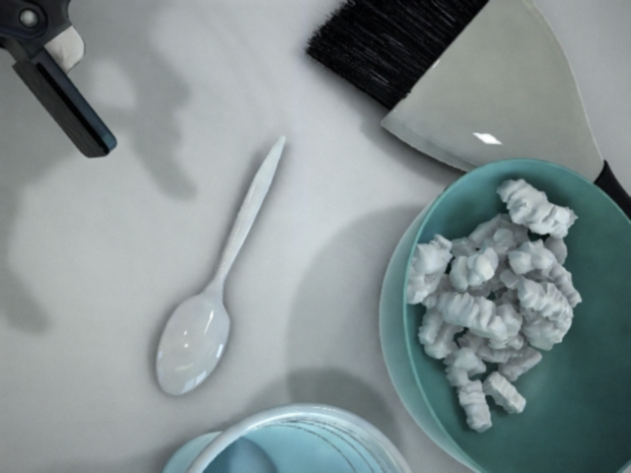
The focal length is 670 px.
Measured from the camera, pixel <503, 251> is 15.0 in away.
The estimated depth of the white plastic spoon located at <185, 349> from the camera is 12.6 in.
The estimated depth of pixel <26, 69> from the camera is 8.2 in.
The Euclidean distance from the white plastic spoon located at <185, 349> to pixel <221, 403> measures 1.5 in.
